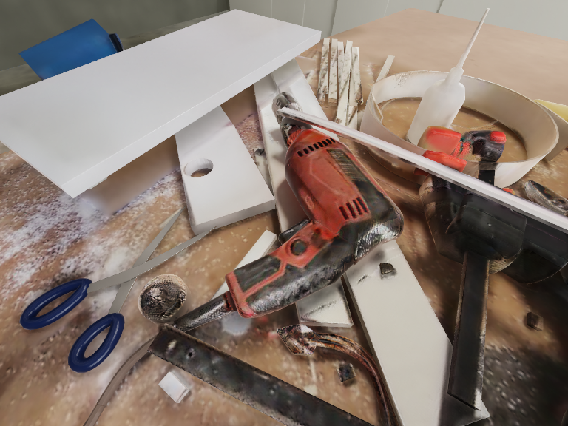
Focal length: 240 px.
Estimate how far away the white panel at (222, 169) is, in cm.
31.2
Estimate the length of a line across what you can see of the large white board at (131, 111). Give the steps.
Real span ≈ 45.8 cm
Endpoints: (17, 154), (317, 43)
Apparent span = sqrt((317 - 17)^2 + (154 - 43)^2) = 320 px
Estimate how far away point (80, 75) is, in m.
0.318
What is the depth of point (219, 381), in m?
0.141
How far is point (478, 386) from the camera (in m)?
0.160
